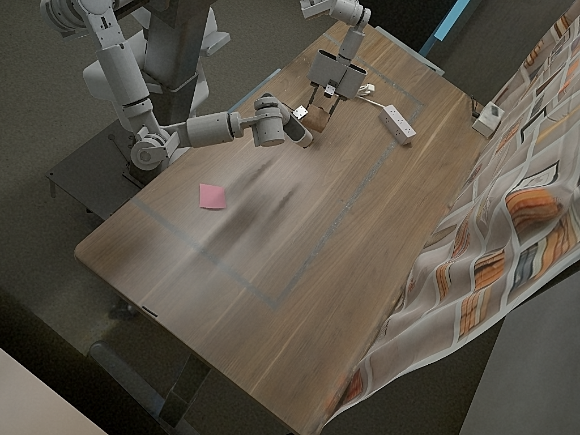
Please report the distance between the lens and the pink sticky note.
Estimated at 1.57 m.

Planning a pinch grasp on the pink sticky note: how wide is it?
Something like 0.07 m.

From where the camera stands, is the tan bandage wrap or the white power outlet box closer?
That would be the tan bandage wrap.

